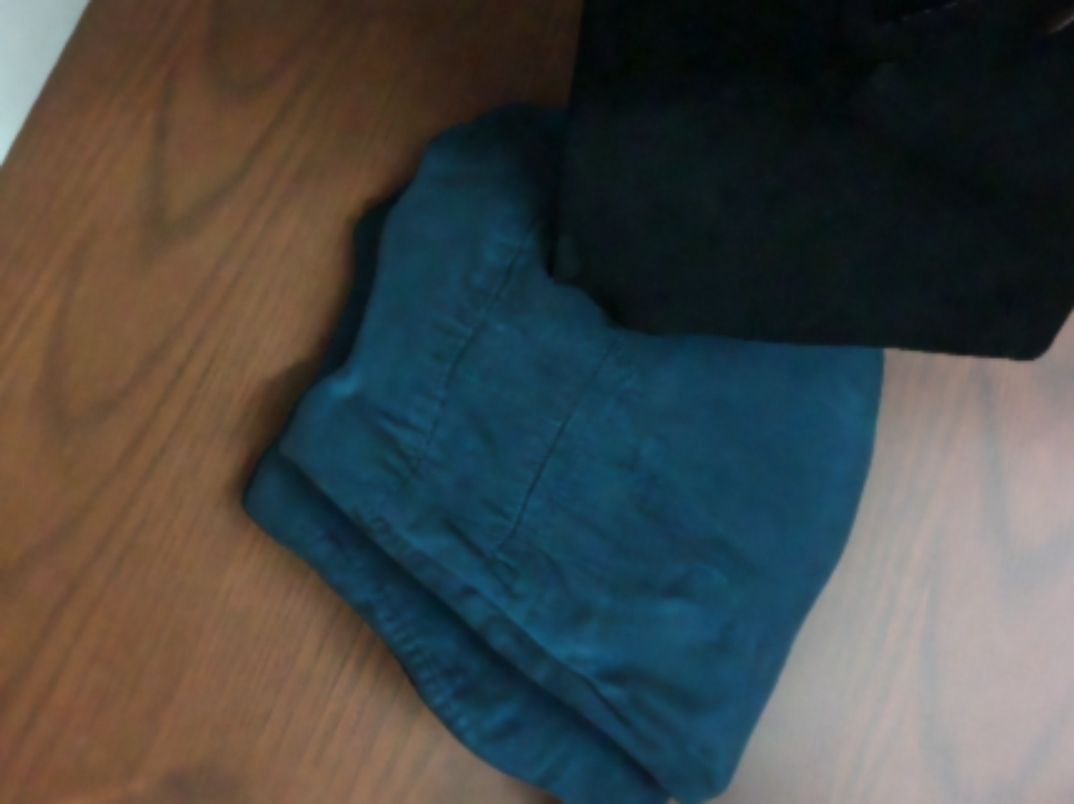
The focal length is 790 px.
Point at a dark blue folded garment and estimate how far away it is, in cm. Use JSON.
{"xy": [589, 504], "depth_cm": 34.0}
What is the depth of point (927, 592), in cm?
37.5
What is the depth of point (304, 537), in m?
0.343
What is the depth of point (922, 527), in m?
0.382
